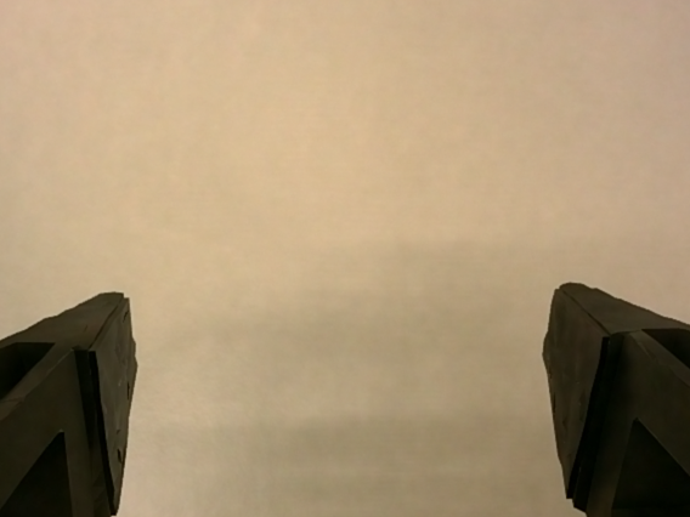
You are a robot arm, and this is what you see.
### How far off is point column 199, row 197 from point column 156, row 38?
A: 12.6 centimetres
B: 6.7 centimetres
B: 6.7 centimetres

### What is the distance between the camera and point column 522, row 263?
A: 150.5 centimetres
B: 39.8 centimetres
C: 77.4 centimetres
B: 39.8 centimetres

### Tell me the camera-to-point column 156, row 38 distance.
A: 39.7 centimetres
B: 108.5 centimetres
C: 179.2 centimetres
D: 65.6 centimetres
A: 39.7 centimetres

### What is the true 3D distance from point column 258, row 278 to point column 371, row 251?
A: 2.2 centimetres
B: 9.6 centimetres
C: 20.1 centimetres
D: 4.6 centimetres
D: 4.6 centimetres

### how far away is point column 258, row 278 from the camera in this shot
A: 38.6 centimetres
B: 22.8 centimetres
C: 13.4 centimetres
A: 38.6 centimetres

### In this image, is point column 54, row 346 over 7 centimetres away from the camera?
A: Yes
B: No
A: Yes

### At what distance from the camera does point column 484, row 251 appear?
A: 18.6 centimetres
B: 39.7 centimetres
B: 39.7 centimetres

